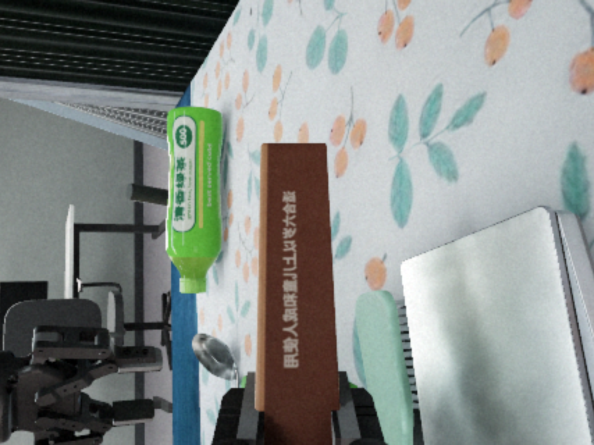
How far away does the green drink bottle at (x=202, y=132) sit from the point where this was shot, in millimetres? 647
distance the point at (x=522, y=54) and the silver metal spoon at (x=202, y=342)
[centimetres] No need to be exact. 47
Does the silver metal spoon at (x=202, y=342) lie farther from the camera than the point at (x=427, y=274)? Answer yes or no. yes
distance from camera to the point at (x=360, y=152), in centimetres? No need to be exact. 38
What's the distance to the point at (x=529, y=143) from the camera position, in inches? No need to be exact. 10
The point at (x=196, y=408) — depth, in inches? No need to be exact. 30
